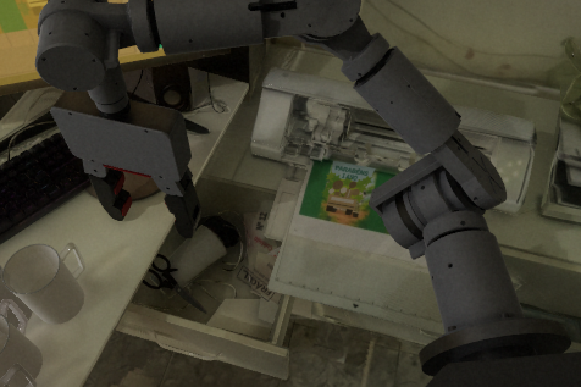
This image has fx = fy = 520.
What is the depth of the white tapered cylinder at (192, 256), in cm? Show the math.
Real size ≈ 12.6 cm
Opposite edges: (170, 275), (217, 236)
Size in the image = √((217 − 170)² + (275 − 236)²) = 61 px
Depth = focal length × real size ÷ size in the image = 520 × 12.6 ÷ 61 = 107.4 cm
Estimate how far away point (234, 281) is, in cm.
115.0
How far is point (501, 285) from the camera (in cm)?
60.1
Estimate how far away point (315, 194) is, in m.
1.064
